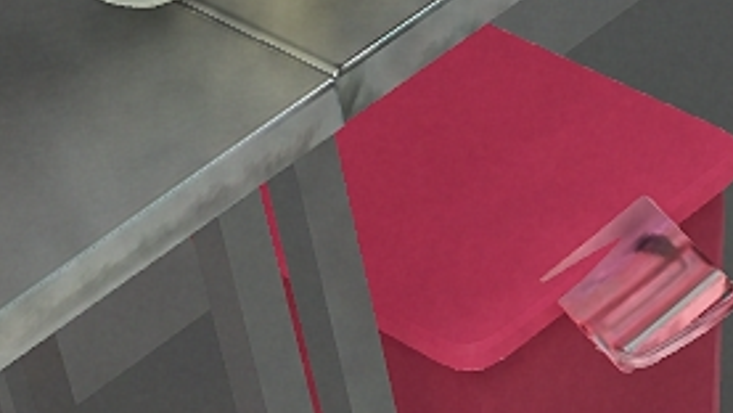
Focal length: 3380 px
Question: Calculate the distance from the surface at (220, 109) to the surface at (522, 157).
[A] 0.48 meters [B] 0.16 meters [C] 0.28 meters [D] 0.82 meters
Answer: A

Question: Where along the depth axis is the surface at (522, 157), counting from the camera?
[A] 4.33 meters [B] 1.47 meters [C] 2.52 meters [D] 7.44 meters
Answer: C

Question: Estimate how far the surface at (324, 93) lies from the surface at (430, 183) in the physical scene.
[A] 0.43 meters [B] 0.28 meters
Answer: A

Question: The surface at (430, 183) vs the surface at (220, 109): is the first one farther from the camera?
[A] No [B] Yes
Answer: B

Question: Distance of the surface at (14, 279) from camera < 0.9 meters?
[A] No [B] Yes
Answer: A

